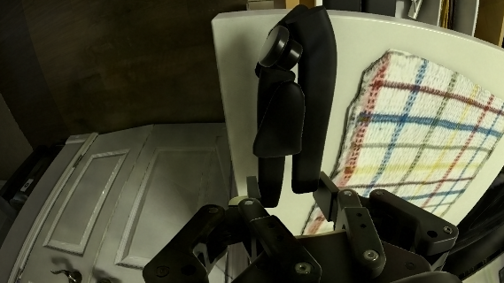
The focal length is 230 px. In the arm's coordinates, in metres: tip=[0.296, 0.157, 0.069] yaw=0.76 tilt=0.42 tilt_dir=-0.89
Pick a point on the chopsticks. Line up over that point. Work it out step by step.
Chopsticks: at (446, 0)
Where the gripper would land: (280, 158)
Offset right in the picture ~ 0.273 m
Offset up in the picture ~ 0.167 m
Picture right, in the arm's axes = (cos(yaw), sin(yaw)) = (cos(0.76), sin(0.76)) = (0.725, 0.689)
Picture up, in the arm's axes = (-sin(yaw), cos(yaw)) = (-0.689, 0.725)
Move = offset right * picture right + offset up * picture up = 0.273 * (0.725, 0.689) + 0.167 * (-0.689, 0.725) = (0.083, 0.309) m
New position = tip + move = (0.296, 0.157) + (0.083, 0.309) = (0.379, 0.466) m
Length of the move = sqrt(0.083**2 + 0.309**2) = 0.320 m
Lined up to begin with (within 0.02 m)? 0.320 >= 0.02, so no
